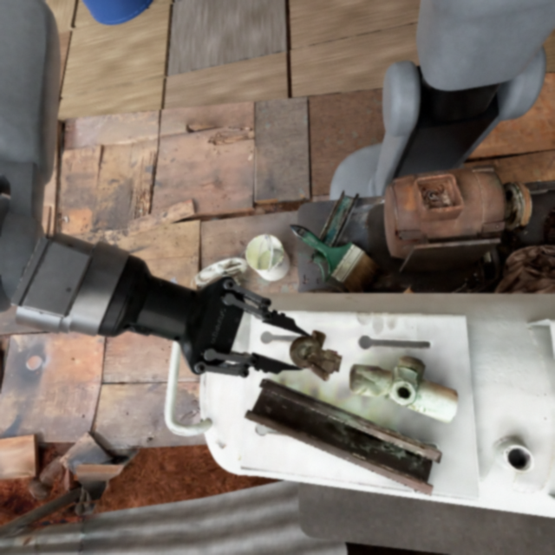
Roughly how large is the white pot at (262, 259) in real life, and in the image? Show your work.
Actual size ≈ 23.6 cm
Opposite edges: (255, 237), (279, 279)
Size in the image = √((279 - 255)² + (279 - 237)²) = 48 px
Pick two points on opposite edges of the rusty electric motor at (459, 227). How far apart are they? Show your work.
Actual size ≈ 21.8 cm
Opposite edges: (452, 169), (464, 268)
Size in the image = √((464 - 452)² + (268 - 169)²) = 100 px
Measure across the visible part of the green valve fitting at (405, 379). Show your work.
Actual size ≈ 5.3 cm
Opposite edges: (398, 405), (413, 357)
Size in the image = √((413 - 398)² + (405 - 357)²) = 50 px
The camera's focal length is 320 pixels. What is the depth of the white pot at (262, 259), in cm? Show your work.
Depth = focal length × actual size / size in the image = 320 × 23.6 / 48 = 157.3 cm
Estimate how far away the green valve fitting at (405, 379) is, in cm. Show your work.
Depth = focal length × actual size / size in the image = 320 × 5.3 / 50 = 33.9 cm
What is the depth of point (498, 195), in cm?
58.1
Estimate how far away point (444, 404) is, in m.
0.315
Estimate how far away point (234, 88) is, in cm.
194.9
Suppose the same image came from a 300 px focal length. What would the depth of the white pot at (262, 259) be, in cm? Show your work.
Depth = focal length × actual size / size in the image = 300 × 23.6 / 48 = 147.5 cm
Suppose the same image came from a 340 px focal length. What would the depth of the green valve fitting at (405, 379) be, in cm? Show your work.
Depth = focal length × actual size / size in the image = 340 × 5.3 / 50 = 36.0 cm
